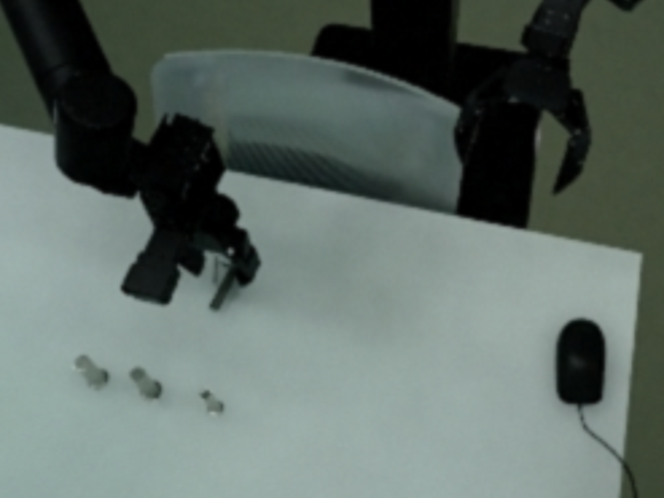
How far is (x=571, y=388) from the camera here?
1.035 metres

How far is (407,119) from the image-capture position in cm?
115.5

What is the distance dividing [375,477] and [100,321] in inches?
16.65

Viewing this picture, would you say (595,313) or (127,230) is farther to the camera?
(127,230)

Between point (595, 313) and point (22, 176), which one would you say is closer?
point (595, 313)

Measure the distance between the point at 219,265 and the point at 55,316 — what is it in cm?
22.2

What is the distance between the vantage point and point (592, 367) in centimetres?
103.7

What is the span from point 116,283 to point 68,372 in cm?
13.1

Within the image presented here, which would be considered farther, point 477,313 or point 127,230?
point 127,230

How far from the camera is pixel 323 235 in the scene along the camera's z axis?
1191 mm

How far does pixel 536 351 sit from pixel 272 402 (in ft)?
1.150

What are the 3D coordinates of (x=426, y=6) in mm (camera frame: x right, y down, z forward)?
(166, -427, 1414)

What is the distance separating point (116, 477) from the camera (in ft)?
3.489

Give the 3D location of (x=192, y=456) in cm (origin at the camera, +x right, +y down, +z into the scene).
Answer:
(-16.8, 25.2, 106.7)

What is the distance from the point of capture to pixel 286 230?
1.199 metres

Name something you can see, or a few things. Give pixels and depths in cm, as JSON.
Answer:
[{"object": "black computer mouse", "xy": [576, 335], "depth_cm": 105.4}]

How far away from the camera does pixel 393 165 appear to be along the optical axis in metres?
1.217

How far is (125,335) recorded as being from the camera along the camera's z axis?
1.146 metres
